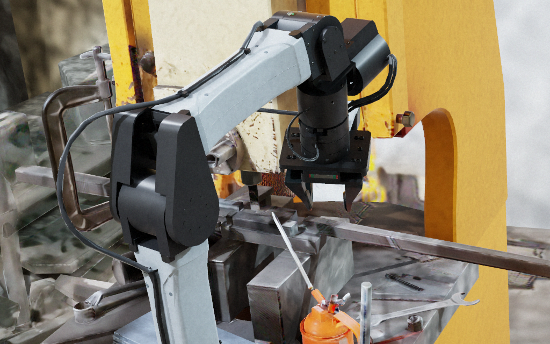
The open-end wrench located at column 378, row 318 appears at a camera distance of 160.3 cm.
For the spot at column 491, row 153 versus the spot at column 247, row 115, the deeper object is the spot at column 491, row 153.
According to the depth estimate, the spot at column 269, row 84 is 112.2 cm from the camera.
